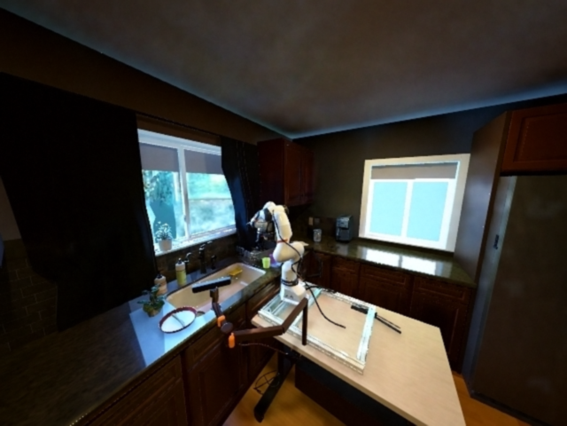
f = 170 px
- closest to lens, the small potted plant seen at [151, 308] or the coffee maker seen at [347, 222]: small potted plant
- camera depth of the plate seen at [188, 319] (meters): 1.01
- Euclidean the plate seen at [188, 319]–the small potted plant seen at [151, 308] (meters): 0.21
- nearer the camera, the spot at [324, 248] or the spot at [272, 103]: spot at [272, 103]
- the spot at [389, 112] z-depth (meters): 1.79
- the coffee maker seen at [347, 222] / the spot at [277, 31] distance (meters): 1.98
